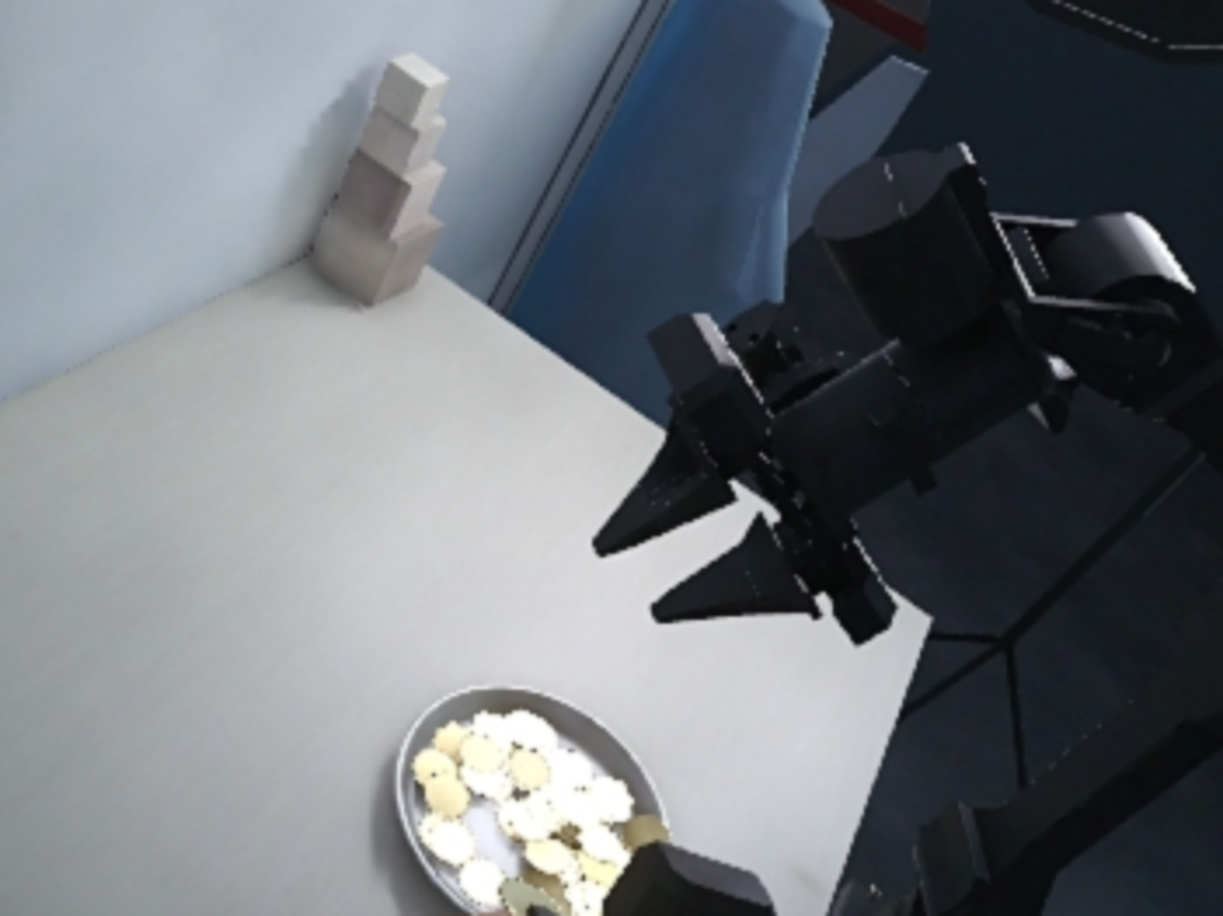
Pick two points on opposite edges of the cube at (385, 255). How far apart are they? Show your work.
Actual span ≈ 10.6 cm
Opposite edges: (321, 225), (421, 272)
Span in pixels = sqrt((421 - 321)^2 + (272 - 225)^2) = 110 px
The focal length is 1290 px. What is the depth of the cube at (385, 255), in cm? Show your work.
Distance = focal length * actual span / span in pixels = 1290 * 10.6 / 110 = 124.3 cm
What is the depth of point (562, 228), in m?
2.419
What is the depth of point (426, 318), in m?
1.255
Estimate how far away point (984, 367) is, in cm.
55.0
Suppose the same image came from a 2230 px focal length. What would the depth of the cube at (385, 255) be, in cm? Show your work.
Distance = focal length * actual span / span in pixels = 2230 * 10.6 / 110 = 214.9 cm
